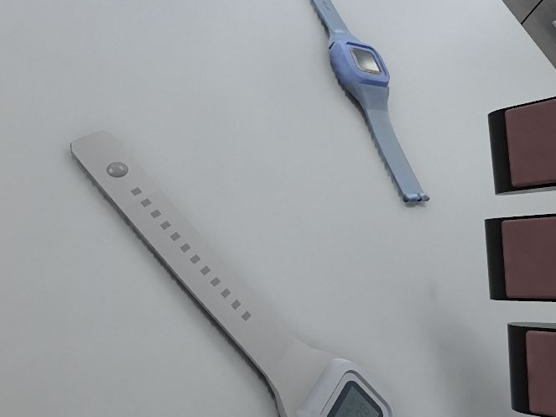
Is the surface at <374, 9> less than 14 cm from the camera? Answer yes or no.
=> no
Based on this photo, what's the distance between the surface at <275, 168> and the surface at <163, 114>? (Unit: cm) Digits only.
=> 5.2
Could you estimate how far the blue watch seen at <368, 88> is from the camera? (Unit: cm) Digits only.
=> 27.8
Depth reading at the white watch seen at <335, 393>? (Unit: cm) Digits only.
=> 16.5
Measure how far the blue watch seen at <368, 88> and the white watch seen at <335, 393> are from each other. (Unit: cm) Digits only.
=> 17.2
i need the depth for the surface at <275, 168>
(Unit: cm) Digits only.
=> 22.1
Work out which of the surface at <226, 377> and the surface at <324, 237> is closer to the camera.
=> surface at <226, 377>
